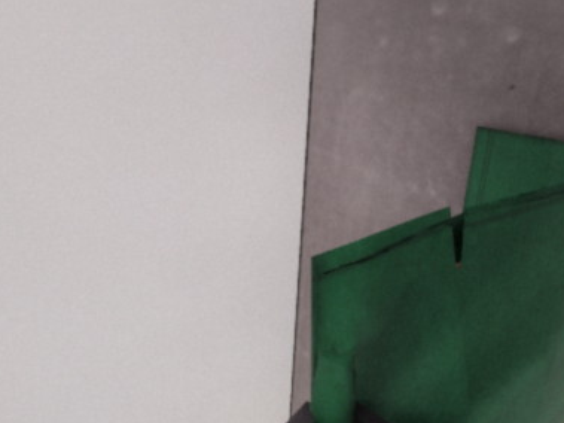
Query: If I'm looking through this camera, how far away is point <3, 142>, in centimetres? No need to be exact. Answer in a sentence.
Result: The camera is separated from point <3, 142> by 48 centimetres.
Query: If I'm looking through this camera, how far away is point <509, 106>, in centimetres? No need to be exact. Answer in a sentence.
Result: The camera is separated from point <509, 106> by 42 centimetres.
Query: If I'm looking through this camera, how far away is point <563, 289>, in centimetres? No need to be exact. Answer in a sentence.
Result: The camera is separated from point <563, 289> by 23 centimetres.
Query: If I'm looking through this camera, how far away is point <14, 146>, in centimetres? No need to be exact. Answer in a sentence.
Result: The camera is separated from point <14, 146> by 49 centimetres.
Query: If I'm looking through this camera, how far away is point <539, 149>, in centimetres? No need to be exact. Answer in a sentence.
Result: The camera is separated from point <539, 149> by 40 centimetres.
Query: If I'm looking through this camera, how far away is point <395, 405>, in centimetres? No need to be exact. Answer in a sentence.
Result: The camera is separated from point <395, 405> by 17 centimetres.
